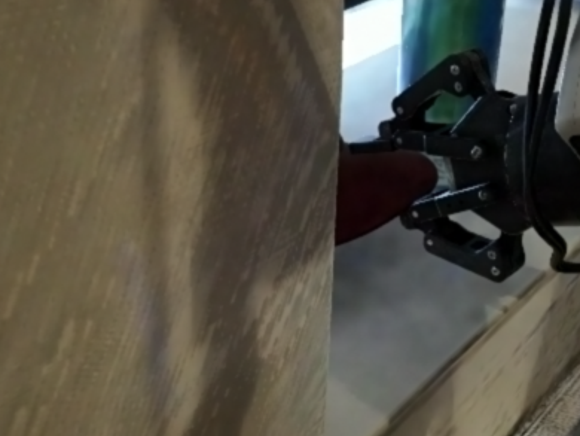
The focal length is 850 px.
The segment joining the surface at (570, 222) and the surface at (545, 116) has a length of 78 mm.
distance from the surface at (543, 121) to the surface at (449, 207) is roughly 117 mm
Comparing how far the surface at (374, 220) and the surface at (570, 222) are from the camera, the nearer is the surface at (570, 222).
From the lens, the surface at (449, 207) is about 491 mm away.
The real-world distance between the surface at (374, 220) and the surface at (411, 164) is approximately 86 mm.
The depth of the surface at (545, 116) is 382 mm.
